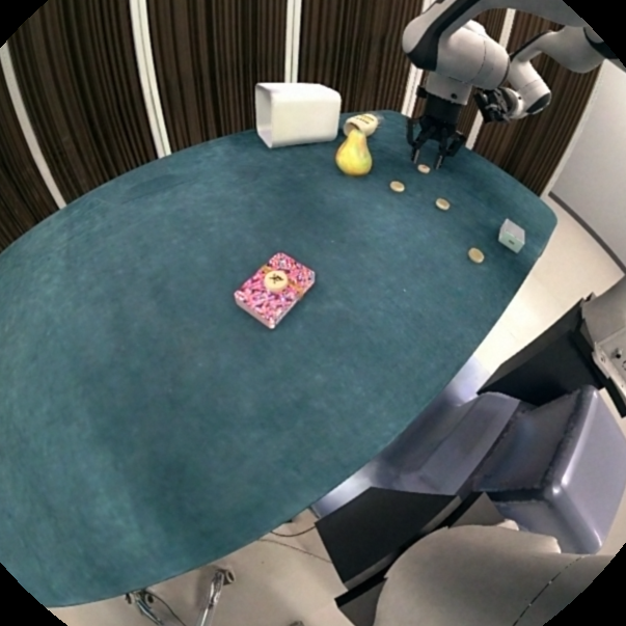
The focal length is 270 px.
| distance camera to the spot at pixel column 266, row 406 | 24.8 cm. |
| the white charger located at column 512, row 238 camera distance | 39.8 cm. |
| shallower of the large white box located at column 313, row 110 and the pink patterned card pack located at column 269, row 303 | The pink patterned card pack. |
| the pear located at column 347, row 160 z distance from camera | 44.8 cm. |
